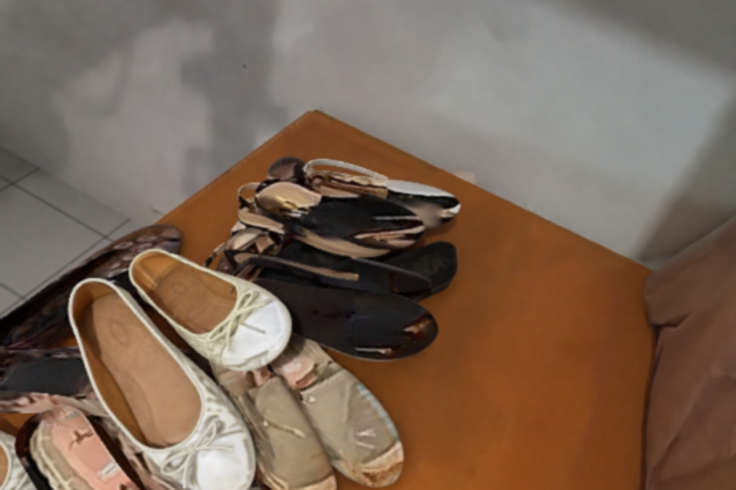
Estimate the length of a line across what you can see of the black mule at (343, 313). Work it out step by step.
Actual span ≈ 7.3 cm
Opposite edges: (339, 350), (346, 289)
Apparent span = √((346 − 339)² + (350 − 289)²) = 61 px
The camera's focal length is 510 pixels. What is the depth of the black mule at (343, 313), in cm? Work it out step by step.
Depth = focal length × actual span ÷ apparent span = 510 × 7.3 ÷ 61 = 61.0 cm
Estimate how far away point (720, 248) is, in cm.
65.5
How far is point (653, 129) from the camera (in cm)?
69.7
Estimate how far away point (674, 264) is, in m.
0.76
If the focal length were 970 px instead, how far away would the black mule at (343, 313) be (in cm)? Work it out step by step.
Depth = focal length × actual span ÷ apparent span = 970 × 7.3 ÷ 61 = 116.1 cm
